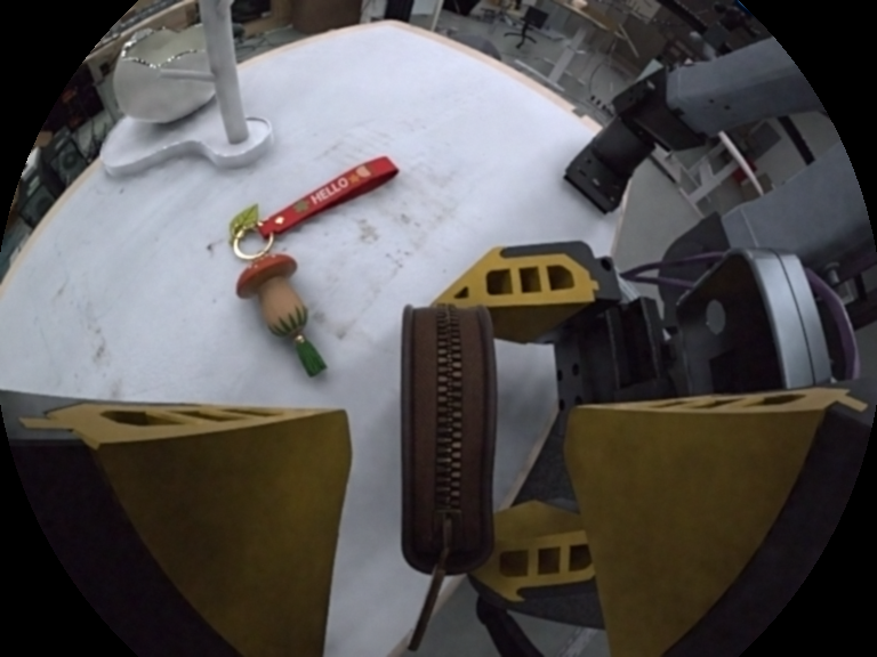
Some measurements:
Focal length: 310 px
### With respect to the TCP, which is closer, point (444, 326) or the mushroom keychain at (265, 282)? Format: JSON
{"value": "point (444, 326)"}

### To point the jaws dead-on at point (220, 108), how much should they move horizontally and vertically in the end effector's frame, in inches? Format: JSON Use signs: + is left and up.
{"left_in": 6.7, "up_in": 6.8}

### In the end effector's frame, what's the up/down move from the current aim to the white peg stand at (198, 131), in inches? Format: JSON Use signs: + is up.
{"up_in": 7.2}

### Quick one: in the hand's frame, is point (471, 355) up or down from the tool line, and how far, in inches? Format: JSON Positive means up.
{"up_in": 0.6}

### Estimate how much forward motion is left before the fingertips draw even with the white peg stand at (198, 131). Give it in inches. Format: JSON
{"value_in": 5.7}

### Where's the white peg stand at (198, 131) relative to the claw, left or right? Format: JSON
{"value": "left"}

### What left-right shift would put the TCP in line with point (471, 355), in inches? Format: JSON Positive means left.
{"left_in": -0.1}

### Along the gripper's pointing direction, how far is the fingertip plane from point (220, 108), in inches? Format: JSON
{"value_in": 4.4}

